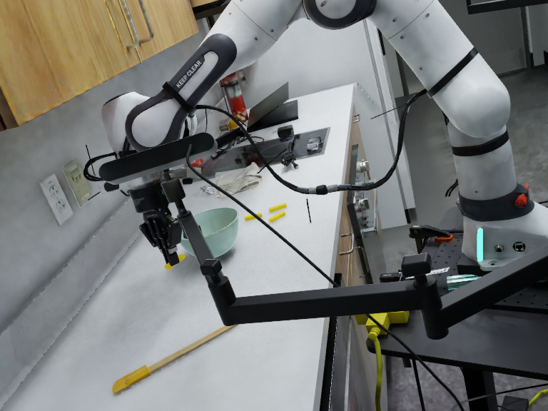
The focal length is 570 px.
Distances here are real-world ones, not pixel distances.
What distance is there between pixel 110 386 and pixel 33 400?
155mm

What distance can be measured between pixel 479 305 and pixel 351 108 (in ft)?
6.25

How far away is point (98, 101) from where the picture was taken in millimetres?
1666

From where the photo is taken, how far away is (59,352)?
3.917 feet

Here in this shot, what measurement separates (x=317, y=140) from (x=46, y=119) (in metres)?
0.94

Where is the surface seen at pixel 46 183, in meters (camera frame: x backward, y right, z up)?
(-1.358, -0.539, 0.051)

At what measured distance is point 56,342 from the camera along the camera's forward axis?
1.24 meters

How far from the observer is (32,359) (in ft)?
3.88

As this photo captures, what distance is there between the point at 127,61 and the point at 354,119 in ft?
5.67

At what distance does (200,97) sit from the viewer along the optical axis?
1007 millimetres

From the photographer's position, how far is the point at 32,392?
1086 millimetres

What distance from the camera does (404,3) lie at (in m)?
0.98

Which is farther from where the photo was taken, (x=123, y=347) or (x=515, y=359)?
(x=123, y=347)

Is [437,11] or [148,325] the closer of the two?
[437,11]

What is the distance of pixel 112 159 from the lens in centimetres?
168.2

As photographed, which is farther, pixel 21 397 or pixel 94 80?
pixel 21 397

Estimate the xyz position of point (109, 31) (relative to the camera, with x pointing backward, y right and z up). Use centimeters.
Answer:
(-105.7, -30.3, 32.1)

